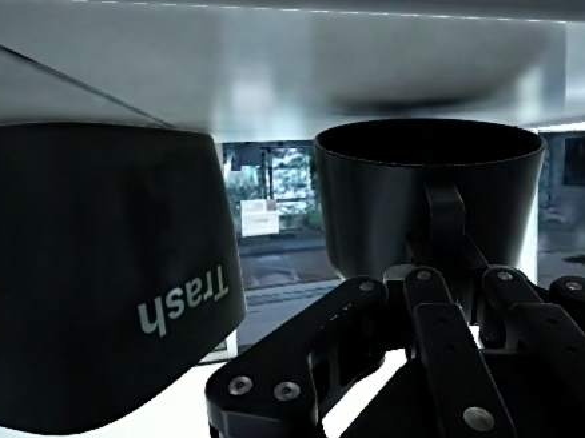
<question>Do you know how far the fingertips are from the black trash bin at (96, 241) in inches?</question>
<answer>7.5</answer>
